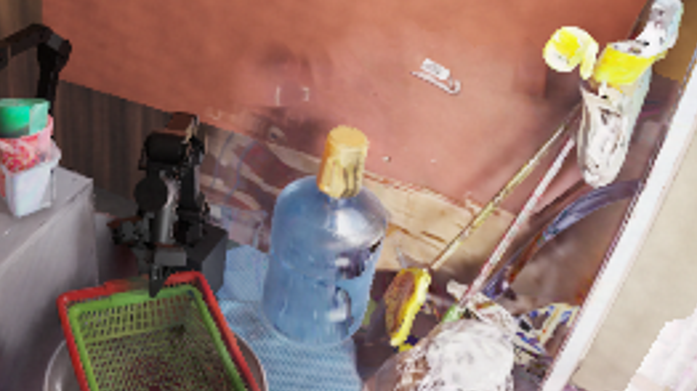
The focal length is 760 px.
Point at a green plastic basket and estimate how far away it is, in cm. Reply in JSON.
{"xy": [192, 333], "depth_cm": 131.9}
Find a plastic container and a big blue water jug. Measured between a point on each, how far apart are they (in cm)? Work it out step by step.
Plastic container: pixel (35, 195), depth ~ 114.8 cm
Big blue water jug: pixel (304, 256), depth ~ 165.9 cm
Gap across the image ~ 45.2 cm
Depth gap = 165.9 - 114.8 = 51.1 cm
Total distance = sqrt(gap across the image**2 + depth gap**2) = sqrt(45.2**2 + 51.1**2) = 68.2 cm
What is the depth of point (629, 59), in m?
1.222
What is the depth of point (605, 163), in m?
1.297
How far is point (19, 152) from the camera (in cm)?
109.8
